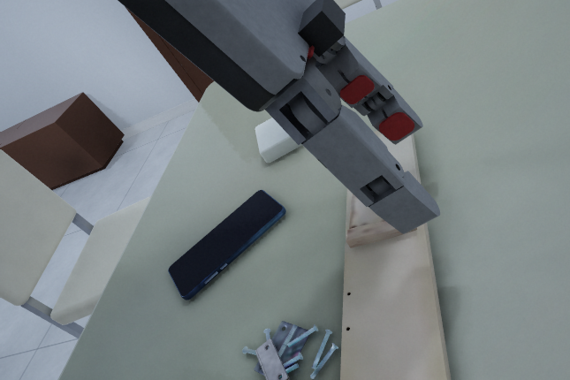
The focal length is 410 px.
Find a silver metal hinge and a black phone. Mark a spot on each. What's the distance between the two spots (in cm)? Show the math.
Silver metal hinge: pixel (271, 359), depth ~ 36.7 cm
Black phone: pixel (194, 272), depth ~ 50.0 cm
Gap in the image plane ~ 12.6 cm
Depth gap = 50.0 - 36.7 = 13.3 cm
Straight-line distance = sqrt(gap in the image plane**2 + depth gap**2) = sqrt(12.6**2 + 13.3**2) = 18.3 cm
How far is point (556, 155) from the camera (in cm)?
40.6
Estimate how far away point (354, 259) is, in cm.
40.0
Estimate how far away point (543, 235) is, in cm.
35.2
